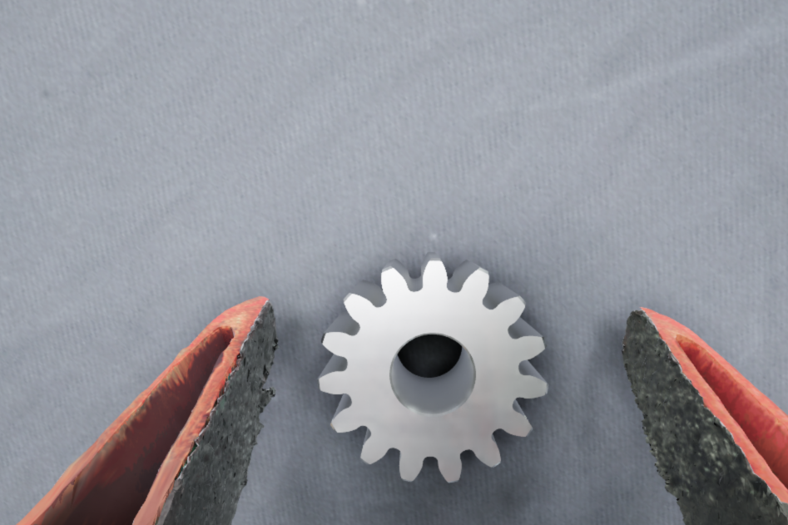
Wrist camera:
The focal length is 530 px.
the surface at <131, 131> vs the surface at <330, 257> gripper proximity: the surface at <330, 257>
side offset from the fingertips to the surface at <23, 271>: left 9.5 centimeters
